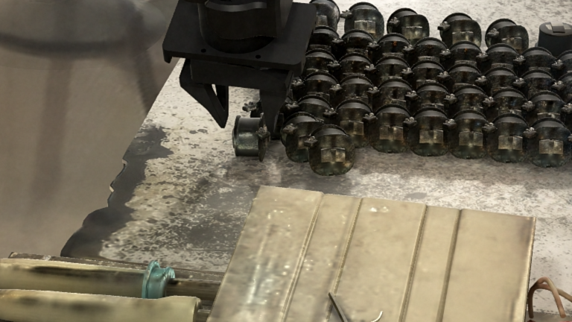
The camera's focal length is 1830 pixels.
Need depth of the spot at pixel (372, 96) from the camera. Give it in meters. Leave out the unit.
1.4
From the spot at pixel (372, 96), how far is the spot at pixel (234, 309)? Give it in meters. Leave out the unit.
0.5
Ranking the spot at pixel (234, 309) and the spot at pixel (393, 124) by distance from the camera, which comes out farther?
spot at pixel (393, 124)
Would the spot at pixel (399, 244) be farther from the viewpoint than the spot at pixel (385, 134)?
No.
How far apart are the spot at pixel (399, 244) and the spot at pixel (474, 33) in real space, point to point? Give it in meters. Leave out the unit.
0.5
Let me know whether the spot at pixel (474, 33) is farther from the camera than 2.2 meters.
No.
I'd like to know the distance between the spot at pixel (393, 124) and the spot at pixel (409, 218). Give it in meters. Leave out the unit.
0.3
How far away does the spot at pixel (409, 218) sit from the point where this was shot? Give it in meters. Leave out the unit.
1.1
